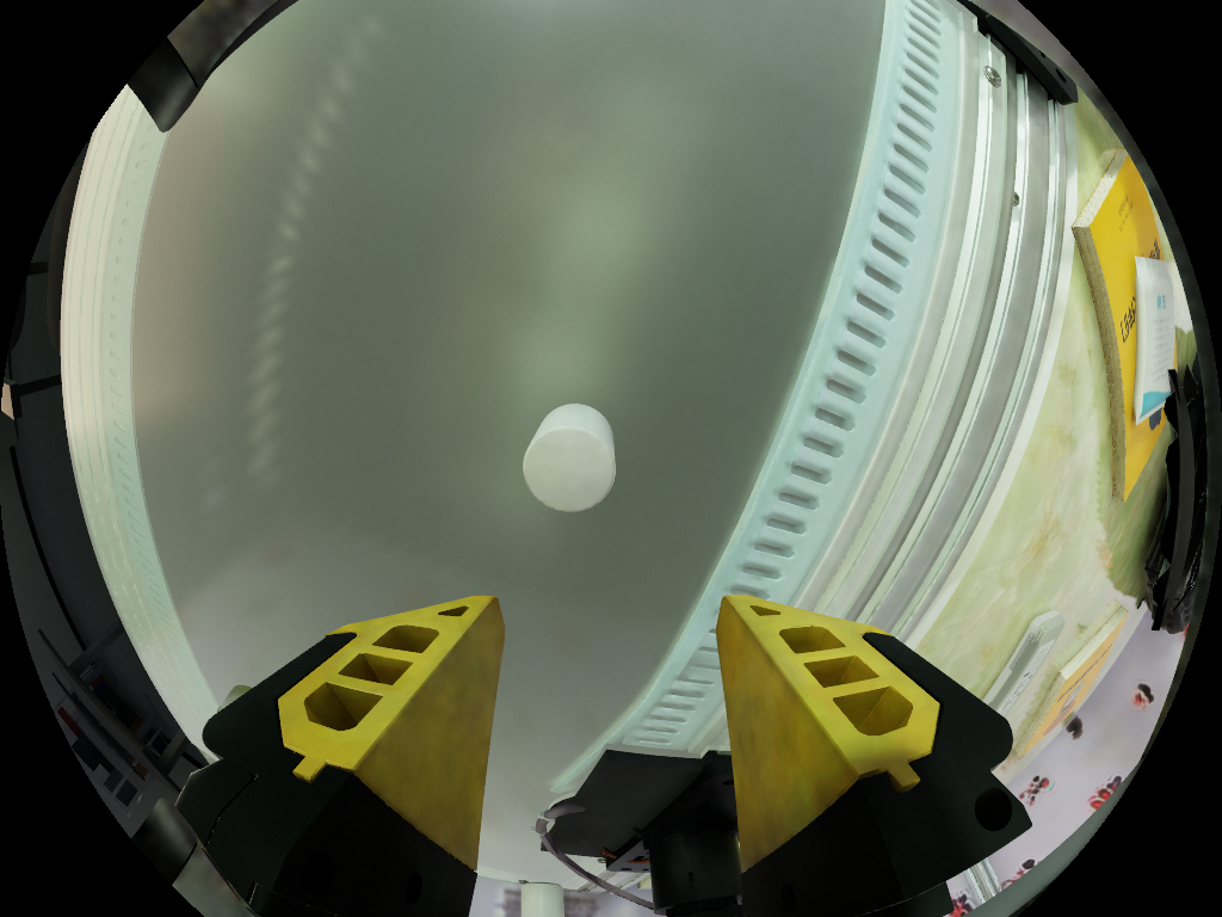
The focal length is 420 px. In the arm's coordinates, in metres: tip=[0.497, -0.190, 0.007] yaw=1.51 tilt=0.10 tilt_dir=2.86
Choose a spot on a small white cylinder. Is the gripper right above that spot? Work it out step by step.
Small white cylinder: pixel (584, 477)
Where the gripper would land: (608, 520)
Error right in the picture ≈ -0.006 m
Error up in the picture ≈ 0.027 m
Picture right, in the arm's axes = (cos(yaw), sin(yaw)) = (cos(1.51), sin(1.51)) = (0.061, 0.998)
Picture up, in the arm's axes = (-sin(yaw), cos(yaw)) = (-0.998, 0.061)
Move = error right · picture right + error up · picture up = -0.006 · (0.061, 0.998) + 0.027 · (-0.998, 0.061) = (-0.027, -0.004) m
New position = tip + move = (0.497, -0.190) + (-0.027, -0.004) = (0.470, -0.194) m
Distance to move = √((-0.027)² + (-0.004)²) = 0.027 m
Lined up (within 0.02 m)? 0.027 ≥ 0.02, so no
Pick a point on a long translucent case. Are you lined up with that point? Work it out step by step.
Long translucent case: pixel (1042, 627)
Where the gripper would land: (608, 520)
Error right in the picture ≈ 0.308 m
Error up in the picture ≈ -0.104 m
Picture right, in the arm's axes = (cos(yaw), sin(yaw)) = (cos(1.51), sin(1.51)) = (0.061, 0.998)
Picture up, in the arm's axes = (-sin(yaw), cos(yaw)) = (-0.998, 0.061)
Move = error right · picture right + error up · picture up = 0.308 · (0.061, 0.998) + (-0.104) · (-0.998, 0.061) = (0.123, 0.301) m
New position = tip + move = (0.497, -0.190) + (0.123, 0.301) = (0.620, 0.111) m
Distance to move = √(0.123² + 0.301²) = 0.325 m
Lined up (within 0.02 m)? 0.325 ≥ 0.02, so no
